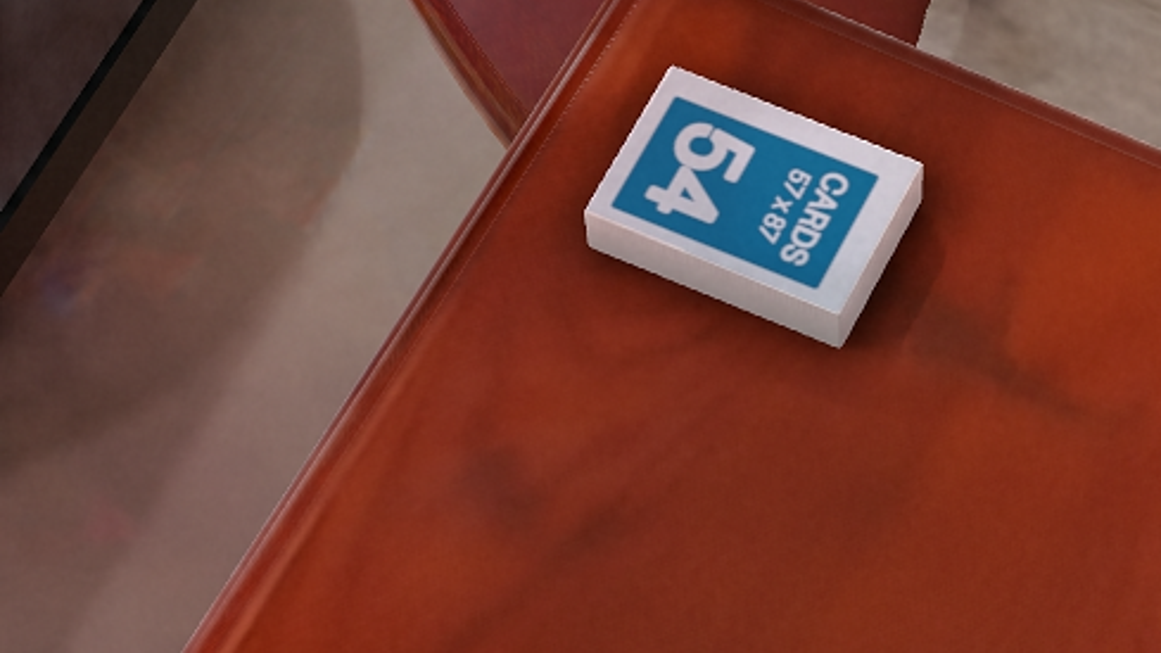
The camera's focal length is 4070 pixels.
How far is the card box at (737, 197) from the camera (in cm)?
112.7
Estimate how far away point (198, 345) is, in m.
2.07
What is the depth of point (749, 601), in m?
1.07
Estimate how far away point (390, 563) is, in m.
1.08
